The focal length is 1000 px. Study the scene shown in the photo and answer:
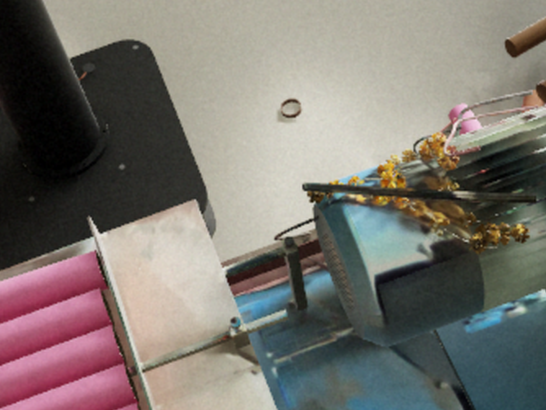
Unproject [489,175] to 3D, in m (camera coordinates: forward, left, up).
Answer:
(1.269, -0.273, 0.036)

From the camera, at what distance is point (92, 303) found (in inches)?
49.22

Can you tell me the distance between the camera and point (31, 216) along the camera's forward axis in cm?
200.9

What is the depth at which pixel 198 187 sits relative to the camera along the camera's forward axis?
2.000 metres

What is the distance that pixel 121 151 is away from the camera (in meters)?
2.073

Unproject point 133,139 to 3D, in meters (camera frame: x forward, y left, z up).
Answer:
(2.086, 0.291, 0.135)

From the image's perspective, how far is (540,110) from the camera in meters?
1.334

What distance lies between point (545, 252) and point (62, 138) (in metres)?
1.052

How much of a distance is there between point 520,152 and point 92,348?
0.595 metres

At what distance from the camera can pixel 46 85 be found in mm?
1858

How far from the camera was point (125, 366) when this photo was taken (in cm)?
124.1

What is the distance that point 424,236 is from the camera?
1.231 meters

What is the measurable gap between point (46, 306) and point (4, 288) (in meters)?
0.058

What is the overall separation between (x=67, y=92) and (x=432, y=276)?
0.949 m

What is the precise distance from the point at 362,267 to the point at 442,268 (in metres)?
0.099

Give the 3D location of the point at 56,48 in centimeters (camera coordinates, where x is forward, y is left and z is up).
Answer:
(184.3, 39.6, 28.6)

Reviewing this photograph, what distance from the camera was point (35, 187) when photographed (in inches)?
80.66
